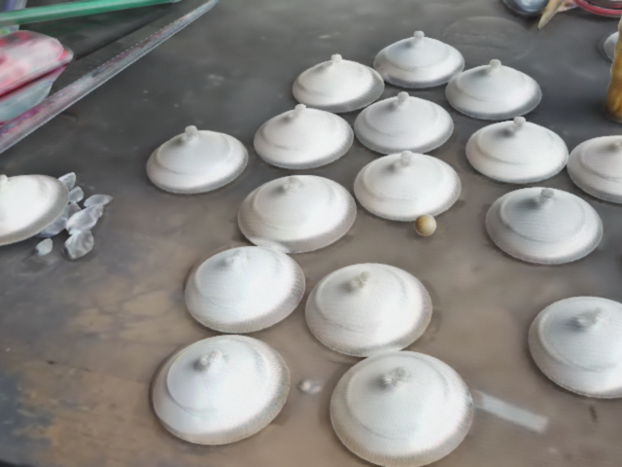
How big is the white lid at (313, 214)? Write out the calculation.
Physical size ≈ 3.2 cm
Edge pixels: (238, 214), (355, 214)
Apparent size = 355 - 238 = 117 px
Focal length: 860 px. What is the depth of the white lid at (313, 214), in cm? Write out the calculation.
Distance = focal length × physical size / apparent size = 860 × 3.2 / 117 = 23.5 cm
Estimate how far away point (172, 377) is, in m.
0.19
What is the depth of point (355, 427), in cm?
17.8
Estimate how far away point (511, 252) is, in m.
0.22
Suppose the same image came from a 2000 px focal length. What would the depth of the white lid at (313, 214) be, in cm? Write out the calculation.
Distance = focal length × physical size / apparent size = 2000 × 3.2 / 117 = 54.7 cm
